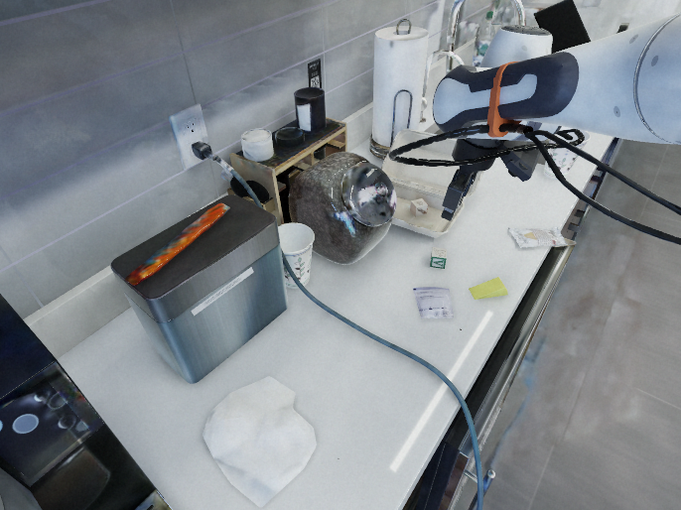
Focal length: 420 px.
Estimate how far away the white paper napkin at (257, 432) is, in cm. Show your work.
Actual span ≈ 16.2 cm
Opposite edges: (225, 397), (297, 475)
Span in pixels = √((297 − 225)² + (475 − 397)²) = 106 px
Distance = focal length × actual span / span in pixels = 420 × 16.2 / 106 = 64.2 cm
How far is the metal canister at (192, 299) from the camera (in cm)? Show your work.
Actual span ≈ 25.0 cm
Opposite edges: (143, 327), (280, 249)
Span in pixels = √((280 − 143)² + (327 − 249)²) = 158 px
Distance = focal length × actual span / span in pixels = 420 × 25.0 / 158 = 66.5 cm
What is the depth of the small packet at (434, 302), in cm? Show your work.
Actual span ≈ 6.4 cm
Opposite edges: (417, 302), (451, 302)
Span in pixels = 451 − 417 = 34 px
Distance = focal length × actual span / span in pixels = 420 × 6.4 / 34 = 79.1 cm
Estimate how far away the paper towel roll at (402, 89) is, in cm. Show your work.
Actual span ≈ 13.3 cm
Opposite edges: (373, 87), (422, 92)
Span in pixels = √((422 − 373)² + (92 − 87)²) = 49 px
Distance = focal length × actual span / span in pixels = 420 × 13.3 / 49 = 114.0 cm
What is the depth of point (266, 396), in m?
0.677
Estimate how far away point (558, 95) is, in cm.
40.6
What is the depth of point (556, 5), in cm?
170.9
